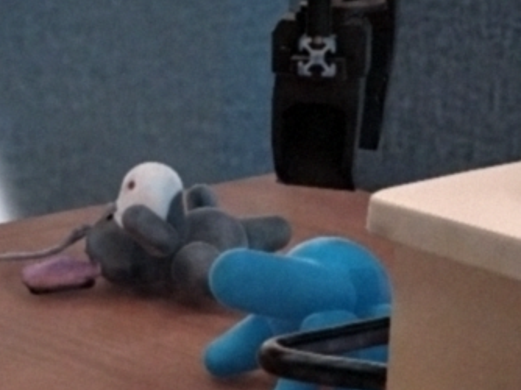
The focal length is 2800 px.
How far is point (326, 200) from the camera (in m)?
1.125
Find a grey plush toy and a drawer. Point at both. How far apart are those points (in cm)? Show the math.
Grey plush toy: pixel (156, 245), depth ≈ 95.1 cm
Drawer: pixel (308, 367), depth ≈ 75.9 cm
Offset across the image ≈ 6.1 cm
Depth offset = 95.1 - 75.9 = 19.2 cm
Distance = √(offset across the image² + depth offset²) = √(6.1² + 19.2²) = 20.1 cm
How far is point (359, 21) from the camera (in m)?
0.791
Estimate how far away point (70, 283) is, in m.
0.967
